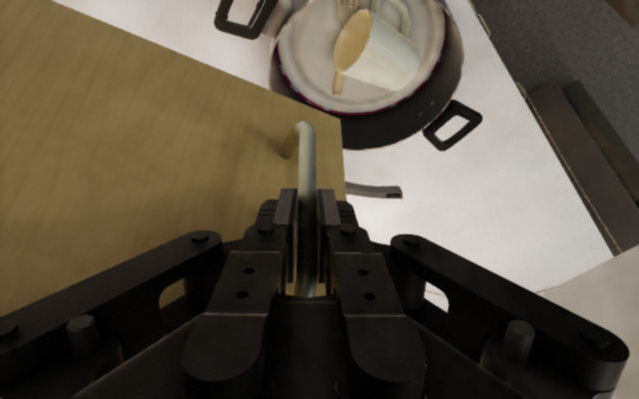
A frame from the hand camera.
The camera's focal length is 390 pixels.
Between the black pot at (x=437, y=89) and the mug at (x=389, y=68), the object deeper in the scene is the black pot.
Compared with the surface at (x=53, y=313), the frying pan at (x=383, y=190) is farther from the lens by 642 mm.
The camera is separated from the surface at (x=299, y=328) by 79 mm.
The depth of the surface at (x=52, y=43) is 179 mm.
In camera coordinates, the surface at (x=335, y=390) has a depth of 65 mm.
